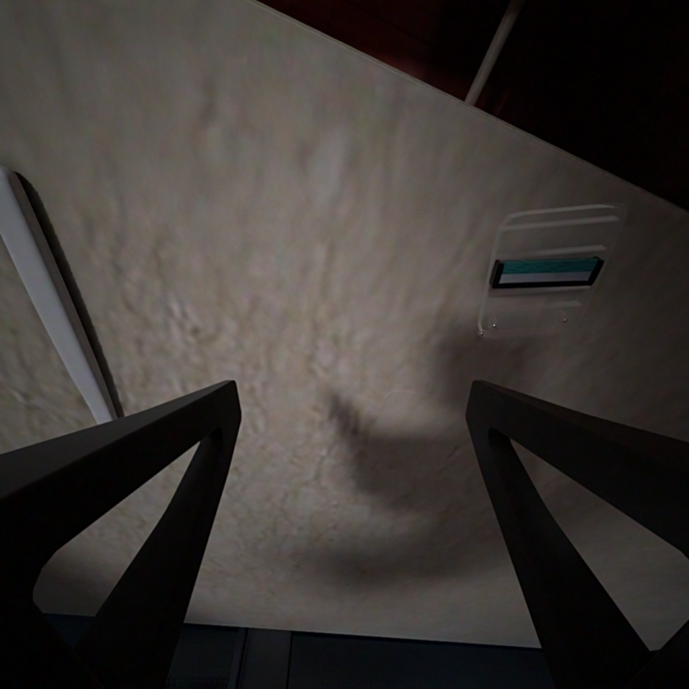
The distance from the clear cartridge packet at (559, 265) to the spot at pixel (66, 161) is 0.179 metres.
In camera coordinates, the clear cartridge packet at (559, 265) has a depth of 0.120 metres.
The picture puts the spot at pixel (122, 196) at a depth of 0.112 metres.
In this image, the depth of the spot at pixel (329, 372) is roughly 0.166 metres.
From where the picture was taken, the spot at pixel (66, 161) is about 0.105 metres away.
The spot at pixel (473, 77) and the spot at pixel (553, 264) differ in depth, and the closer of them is the spot at pixel (553, 264).
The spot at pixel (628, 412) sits 0.187 metres from the camera.
